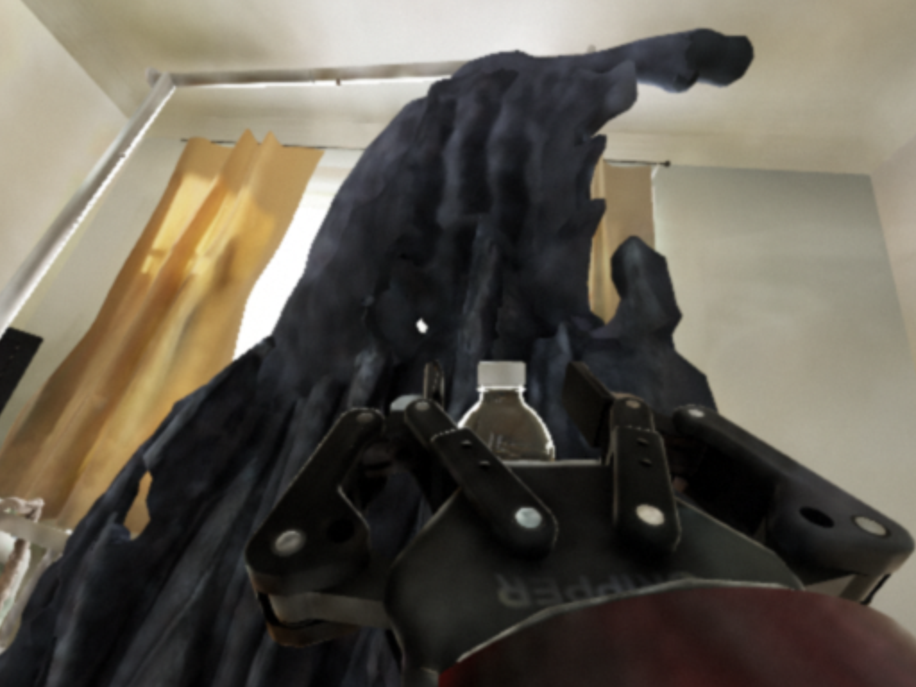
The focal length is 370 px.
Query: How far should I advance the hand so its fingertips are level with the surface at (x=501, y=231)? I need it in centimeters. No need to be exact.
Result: 19 centimeters
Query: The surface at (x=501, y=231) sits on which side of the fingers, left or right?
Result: Right
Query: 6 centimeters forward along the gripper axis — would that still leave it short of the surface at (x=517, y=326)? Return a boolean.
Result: True
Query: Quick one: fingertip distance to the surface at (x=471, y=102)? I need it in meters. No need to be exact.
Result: 0.40 meters
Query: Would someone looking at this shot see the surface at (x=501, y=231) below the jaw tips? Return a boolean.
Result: False
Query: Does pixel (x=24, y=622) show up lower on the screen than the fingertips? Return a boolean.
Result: True
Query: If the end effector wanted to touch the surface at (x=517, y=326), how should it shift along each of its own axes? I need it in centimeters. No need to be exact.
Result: 4 centimeters to the right, 2 centimeters down, 14 centimeters forward
